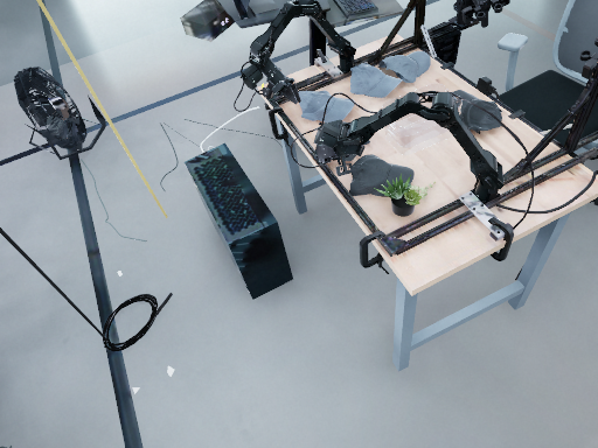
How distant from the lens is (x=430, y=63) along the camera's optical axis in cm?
192.8

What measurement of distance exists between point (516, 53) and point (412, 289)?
1.591 m

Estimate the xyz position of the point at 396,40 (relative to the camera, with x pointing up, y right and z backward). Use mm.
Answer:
(869, 461, -2115)

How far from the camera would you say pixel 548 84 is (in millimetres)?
2283

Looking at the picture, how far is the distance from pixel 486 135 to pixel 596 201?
1.130 meters

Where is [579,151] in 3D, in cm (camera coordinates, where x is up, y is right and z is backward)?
(40.3, 155.2, -247.3)

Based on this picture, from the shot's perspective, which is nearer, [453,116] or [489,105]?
[453,116]

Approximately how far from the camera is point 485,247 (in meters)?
1.331

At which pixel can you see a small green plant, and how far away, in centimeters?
(405, 198), 138.3 centimeters

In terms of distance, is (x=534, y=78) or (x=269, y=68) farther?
(x=534, y=78)

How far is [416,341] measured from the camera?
1.829 metres

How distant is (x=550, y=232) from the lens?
1.622 m

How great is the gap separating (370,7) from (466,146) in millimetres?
1219

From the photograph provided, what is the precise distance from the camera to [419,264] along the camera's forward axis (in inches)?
52.24

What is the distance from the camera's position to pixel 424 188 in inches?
59.33

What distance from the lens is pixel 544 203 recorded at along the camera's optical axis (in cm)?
140.2

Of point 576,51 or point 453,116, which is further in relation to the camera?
point 576,51

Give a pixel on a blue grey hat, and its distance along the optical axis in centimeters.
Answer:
(361, 77), 187.4 centimeters

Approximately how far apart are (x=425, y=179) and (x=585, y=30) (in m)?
1.335
